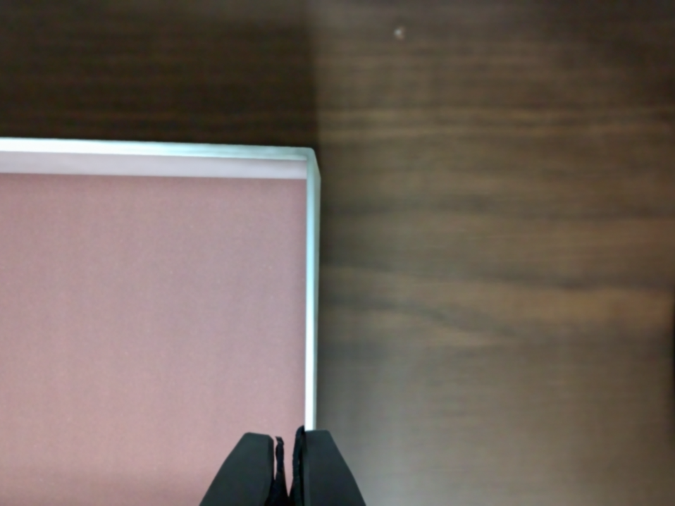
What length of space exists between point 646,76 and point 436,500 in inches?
7.01

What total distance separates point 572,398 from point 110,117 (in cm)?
20.4

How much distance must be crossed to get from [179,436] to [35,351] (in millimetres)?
63

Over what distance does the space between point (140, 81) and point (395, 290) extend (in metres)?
0.123

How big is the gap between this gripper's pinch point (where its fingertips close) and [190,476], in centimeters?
17.4

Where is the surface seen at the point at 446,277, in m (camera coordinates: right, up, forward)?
(0.041, -0.009, 0.255)

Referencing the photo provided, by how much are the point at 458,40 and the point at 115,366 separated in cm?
17.6

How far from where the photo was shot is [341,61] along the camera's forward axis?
0.250 metres

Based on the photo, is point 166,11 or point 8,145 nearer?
point 8,145

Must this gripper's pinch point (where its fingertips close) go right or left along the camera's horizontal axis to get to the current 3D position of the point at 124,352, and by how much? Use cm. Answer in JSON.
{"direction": "left", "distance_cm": 7.3}

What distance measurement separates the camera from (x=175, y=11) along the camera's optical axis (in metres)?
0.248

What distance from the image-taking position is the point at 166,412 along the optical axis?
25.3 cm

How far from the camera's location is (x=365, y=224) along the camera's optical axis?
254mm

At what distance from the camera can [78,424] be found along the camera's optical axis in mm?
253

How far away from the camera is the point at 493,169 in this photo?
0.253m

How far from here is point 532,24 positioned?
25.0cm

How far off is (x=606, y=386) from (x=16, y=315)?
0.736 ft

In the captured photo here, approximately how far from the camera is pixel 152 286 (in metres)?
0.251

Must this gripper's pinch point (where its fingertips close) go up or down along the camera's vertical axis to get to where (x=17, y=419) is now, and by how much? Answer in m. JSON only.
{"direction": "down", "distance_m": 0.033}

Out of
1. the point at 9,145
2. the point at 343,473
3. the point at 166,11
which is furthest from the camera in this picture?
the point at 166,11

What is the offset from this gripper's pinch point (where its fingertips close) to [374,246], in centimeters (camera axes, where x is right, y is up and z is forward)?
(2.1, 3.3, 15.8)

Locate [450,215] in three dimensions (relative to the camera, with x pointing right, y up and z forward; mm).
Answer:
(42, 14, 254)

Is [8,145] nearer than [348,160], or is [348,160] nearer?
[8,145]

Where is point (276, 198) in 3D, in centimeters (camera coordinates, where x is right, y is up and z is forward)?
(-2.3, 2.0, 25.0)

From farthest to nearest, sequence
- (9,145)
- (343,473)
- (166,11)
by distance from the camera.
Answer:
(166,11) → (9,145) → (343,473)

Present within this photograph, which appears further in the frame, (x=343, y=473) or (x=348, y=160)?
(x=348, y=160)

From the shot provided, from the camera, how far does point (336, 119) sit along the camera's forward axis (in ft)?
0.825
